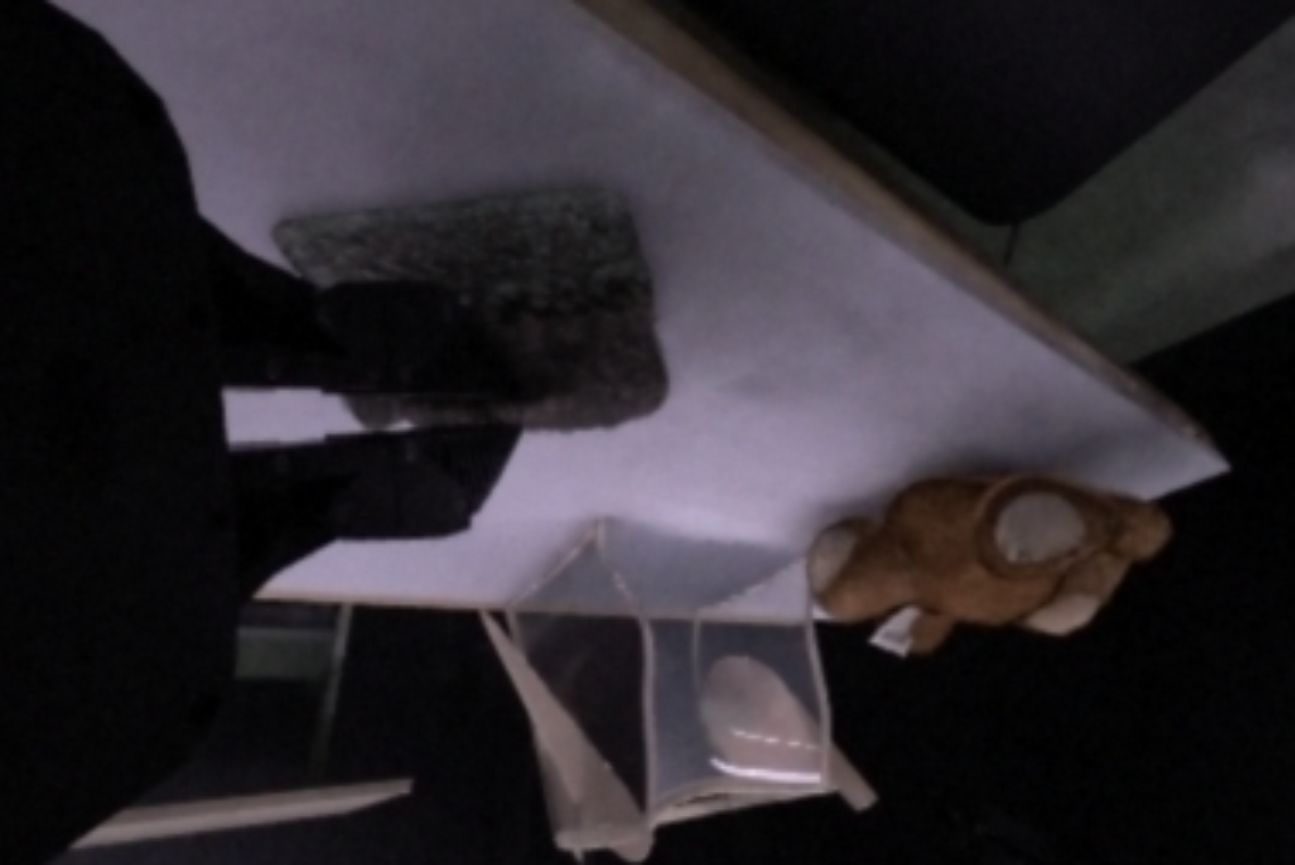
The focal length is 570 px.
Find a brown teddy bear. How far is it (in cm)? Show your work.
Position in the image: (944, 552)
Edges: (978, 475), (1000, 625)
Span in pixels = √((1000 − 978)² + (625 − 475)²) = 152 px
Real span ≈ 11.9 cm
Distance from the camera = focal length × real span ÷ span in pixels = 570 × 11.9 ÷ 152 = 44.6 cm
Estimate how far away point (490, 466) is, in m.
0.18
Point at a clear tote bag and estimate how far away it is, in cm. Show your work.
Position in the image: (726, 671)
Edges: (530, 723), (813, 639)
Span in pixels = √((813 − 530)² + (723 − 639)²) = 295 px
Real span ≈ 25.3 cm
Distance from the camera = focal length × real span ÷ span in pixels = 570 × 25.3 ÷ 295 = 48.9 cm
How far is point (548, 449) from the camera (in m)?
0.35
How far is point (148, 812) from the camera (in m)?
1.02
